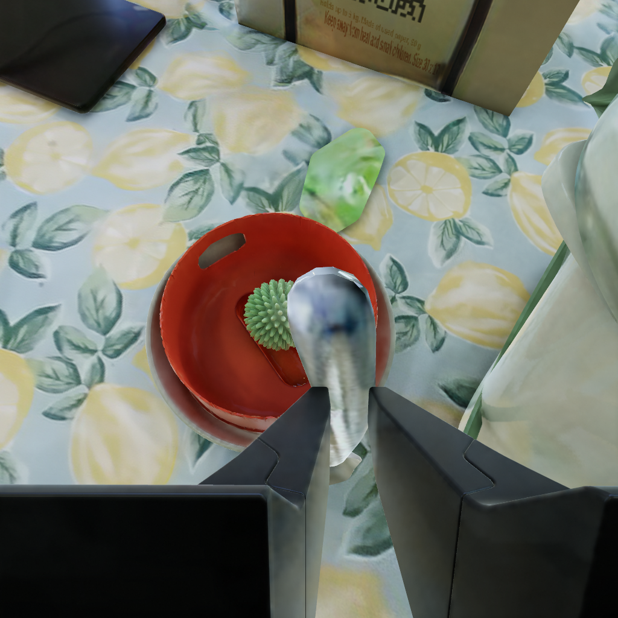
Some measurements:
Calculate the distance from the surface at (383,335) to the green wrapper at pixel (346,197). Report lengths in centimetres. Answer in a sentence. It's about 14.7 cm.
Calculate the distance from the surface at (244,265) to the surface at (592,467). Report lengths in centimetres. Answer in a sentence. It's about 22.2 cm.
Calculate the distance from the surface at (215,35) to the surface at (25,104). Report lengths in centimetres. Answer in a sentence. It's about 19.3 cm.
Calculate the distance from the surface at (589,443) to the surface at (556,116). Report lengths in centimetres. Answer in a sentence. It's about 37.4 cm.
